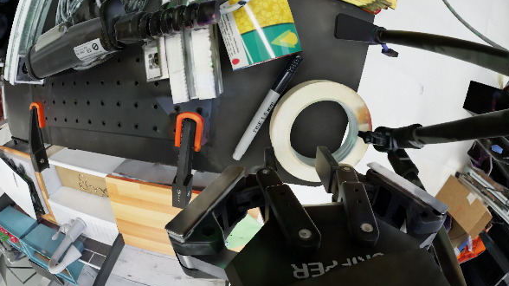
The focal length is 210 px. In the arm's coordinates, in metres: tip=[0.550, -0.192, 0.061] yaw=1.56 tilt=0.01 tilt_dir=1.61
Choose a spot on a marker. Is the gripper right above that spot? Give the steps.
Marker: pixel (289, 68)
Spot straight below the gripper: (286, 135)
Error right in the image ≈ 0.003 m
Error up in the image ≈ 0.067 m
Image right, in the arm's axes = (cos(yaw), sin(yaw)) = (cos(1.56), sin(1.56)) = (0.011, 1.000)
Image up, in the arm's axes = (-sin(yaw), cos(yaw)) = (-1.000, 0.011)
Move = error right × image right + error up × image up = 0.003 × (0.011, 1.000) + 0.067 × (-1.000, 0.011) = (-0.067, 0.004) m
Goal = tip + move = (0.550, -0.192) + (-0.067, 0.004) = (0.483, -0.188) m
Distance to move = √((-0.067)² + 0.004²) = 0.067 m
Lined up (within 0.02 m)? 0.067 ≥ 0.02, so no
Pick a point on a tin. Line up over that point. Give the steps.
Tin: pixel (270, 33)
Spot straight below the gripper: (286, 135)
Error right in the image ≈ -0.019 m
Error up in the image ≈ 0.096 m
Image right, in the arm's axes = (cos(yaw), sin(yaw)) = (cos(1.56), sin(1.56)) = (0.011, 1.000)
Image up, in the arm's axes = (-sin(yaw), cos(yaw)) = (-1.000, 0.011)
Move = error right × image right + error up × image up = -0.019 × (0.011, 1.000) + 0.096 × (-1.000, 0.011) = (-0.096, -0.018) m
Goal = tip + move = (0.550, -0.192) + (-0.096, -0.018) = (0.454, -0.210) m
Distance to move = √((-0.096)² + (-0.018)²) = 0.098 m
Lined up before the move (within 0.02 m)? 0.098 ≥ 0.02, so no
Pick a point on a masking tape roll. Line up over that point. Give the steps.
Masking tape roll: pixel (359, 122)
Spot straight below the gripper: (286, 135)
Error right in the image ≈ 0.080 m
Error up in the image ≈ 0.014 m
Image right, in the arm's axes = (cos(yaw), sin(yaw)) = (cos(1.56), sin(1.56)) = (0.011, 1.000)
Image up, in the arm's axes = (-sin(yaw), cos(yaw)) = (-1.000, 0.011)
Move = error right × image right + error up × image up = 0.080 × (0.011, 1.000) + 0.014 × (-1.000, 0.011) = (-0.013, 0.080) m
Goal = tip + move = (0.550, -0.192) + (-0.013, 0.080) = (0.537, -0.112) m
Distance to move = √((-0.013)² + 0.080²) = 0.081 m
Lined up before the move (within 0.02 m)? 0.081 ≥ 0.02, so no
